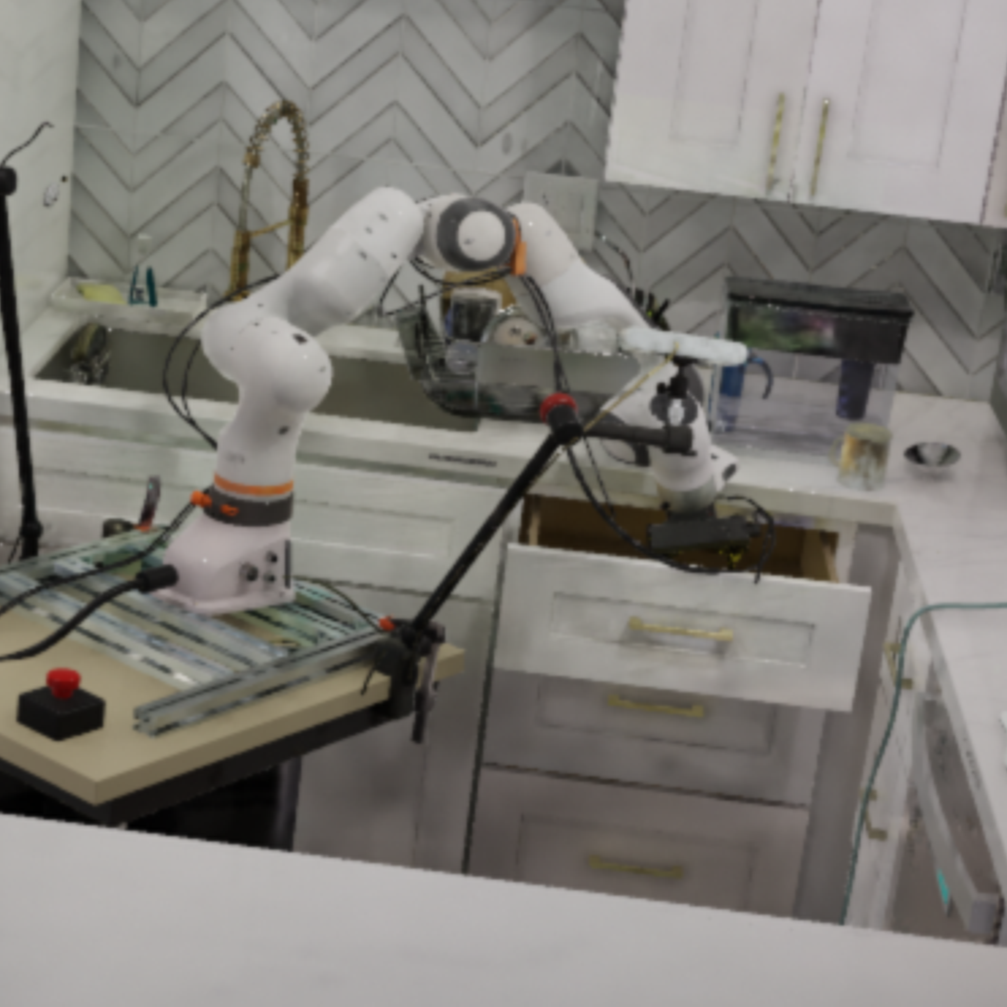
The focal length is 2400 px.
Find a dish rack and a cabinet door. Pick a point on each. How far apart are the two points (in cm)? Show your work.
Dish rack: pixel (489, 394), depth ≈ 389.8 cm
Cabinet door: pixel (736, 82), depth ≈ 375.0 cm
Difference in the image plane ≈ 61.5 cm
Depth difference = 389.8 - 375.0 = 14.8 cm
Distance = √(difference in the image plane² + depth difference²) = √(61.5² + 14.8²) = 63.3 cm
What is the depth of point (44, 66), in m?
3.907
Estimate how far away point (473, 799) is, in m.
3.858
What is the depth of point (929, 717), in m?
3.156
